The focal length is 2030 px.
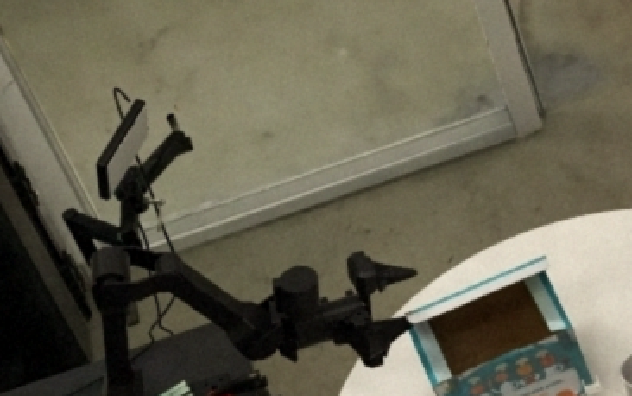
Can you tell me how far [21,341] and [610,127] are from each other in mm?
1455

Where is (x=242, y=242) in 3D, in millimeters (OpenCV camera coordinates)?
(-176, 108, 4871)

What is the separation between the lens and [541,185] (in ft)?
15.40

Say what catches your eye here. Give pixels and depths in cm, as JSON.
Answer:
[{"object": "teal box", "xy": [479, 377], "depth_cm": 312.3}]

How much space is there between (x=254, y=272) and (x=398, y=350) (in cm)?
139.5

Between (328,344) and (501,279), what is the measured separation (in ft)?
4.91

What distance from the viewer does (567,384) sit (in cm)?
317.4

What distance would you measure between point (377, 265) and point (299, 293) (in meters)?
0.15

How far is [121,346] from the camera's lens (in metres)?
2.99

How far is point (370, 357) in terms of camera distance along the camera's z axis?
2.99m

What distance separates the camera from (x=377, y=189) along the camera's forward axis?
15.948 feet

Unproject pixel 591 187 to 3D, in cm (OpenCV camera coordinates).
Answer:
(62.5, -2.4, 463.9)

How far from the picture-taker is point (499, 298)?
3.24 metres

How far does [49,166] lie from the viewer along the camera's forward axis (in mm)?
4694

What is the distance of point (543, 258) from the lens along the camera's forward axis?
3073 mm
